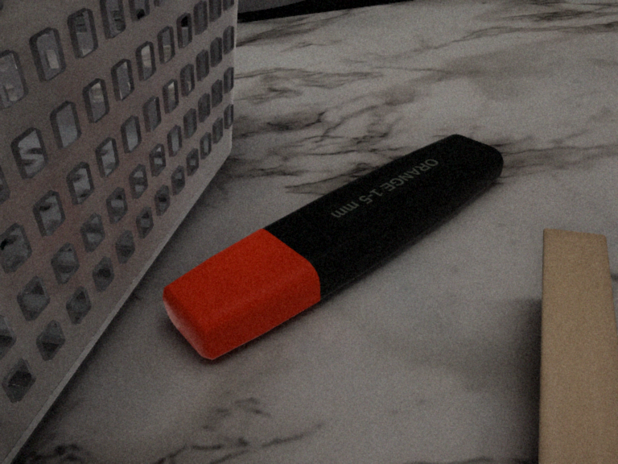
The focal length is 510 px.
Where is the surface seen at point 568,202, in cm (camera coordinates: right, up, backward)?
(8.0, 0.9, -15.9)

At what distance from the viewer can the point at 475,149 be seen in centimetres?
16.8

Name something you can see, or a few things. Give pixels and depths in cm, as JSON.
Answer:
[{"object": "black marker", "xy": [396, 205], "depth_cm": 14.9}]

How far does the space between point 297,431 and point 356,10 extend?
0.295 metres

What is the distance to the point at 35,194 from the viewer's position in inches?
3.80

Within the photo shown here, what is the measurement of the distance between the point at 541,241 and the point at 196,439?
0.107m

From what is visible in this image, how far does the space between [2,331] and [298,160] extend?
4.48 inches

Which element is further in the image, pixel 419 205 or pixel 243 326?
pixel 419 205

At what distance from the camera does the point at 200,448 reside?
0.369ft

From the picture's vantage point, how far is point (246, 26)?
0.344m

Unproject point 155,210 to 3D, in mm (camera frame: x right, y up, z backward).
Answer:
(-44, 6, -149)

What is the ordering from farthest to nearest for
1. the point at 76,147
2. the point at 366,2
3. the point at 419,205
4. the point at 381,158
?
the point at 366,2 → the point at 381,158 → the point at 419,205 → the point at 76,147

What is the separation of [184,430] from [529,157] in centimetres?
14.3

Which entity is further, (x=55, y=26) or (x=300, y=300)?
(x=300, y=300)

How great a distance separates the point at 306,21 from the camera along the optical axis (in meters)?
0.335

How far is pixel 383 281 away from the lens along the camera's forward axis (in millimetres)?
144

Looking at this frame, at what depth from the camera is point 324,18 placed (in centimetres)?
33.4

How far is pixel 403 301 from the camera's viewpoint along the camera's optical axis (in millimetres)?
137
